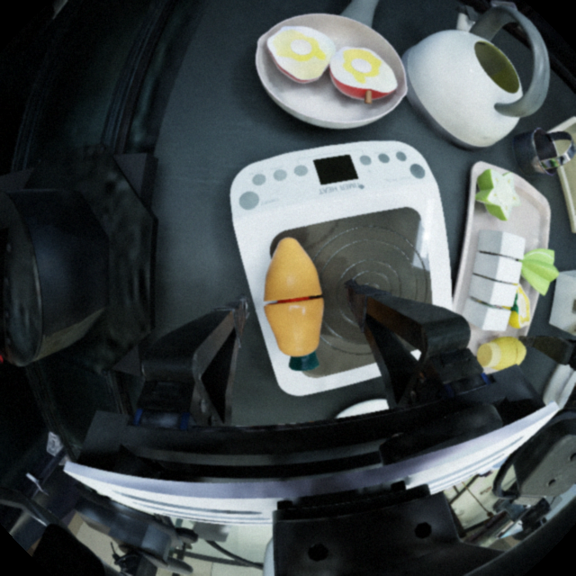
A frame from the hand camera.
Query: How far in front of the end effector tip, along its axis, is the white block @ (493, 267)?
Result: 2.3 cm more.
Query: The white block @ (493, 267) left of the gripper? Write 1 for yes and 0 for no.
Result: 0
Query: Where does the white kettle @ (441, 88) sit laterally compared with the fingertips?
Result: Close to 11.9 cm to the right.
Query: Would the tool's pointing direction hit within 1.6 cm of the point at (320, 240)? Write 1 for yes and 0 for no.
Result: 0
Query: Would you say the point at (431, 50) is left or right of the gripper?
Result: Right for the point at (431, 50).
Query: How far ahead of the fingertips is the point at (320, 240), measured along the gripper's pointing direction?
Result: Estimated 3.1 cm.
